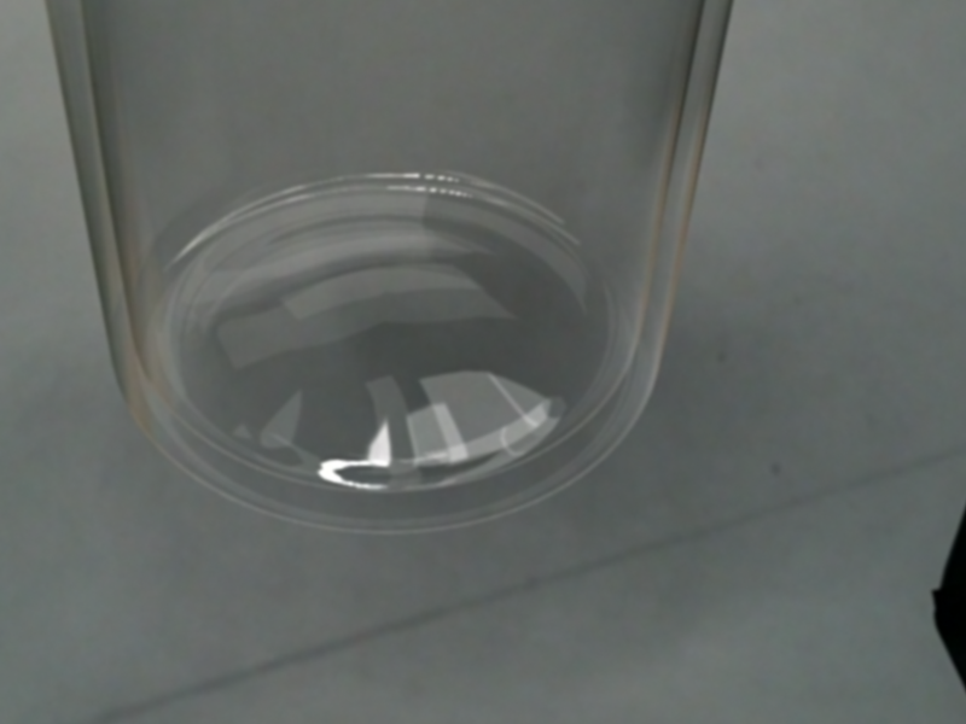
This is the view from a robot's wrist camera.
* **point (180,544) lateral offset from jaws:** left: 0.5 in
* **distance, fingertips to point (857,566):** 4.3 in
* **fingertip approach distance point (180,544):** 2.4 in
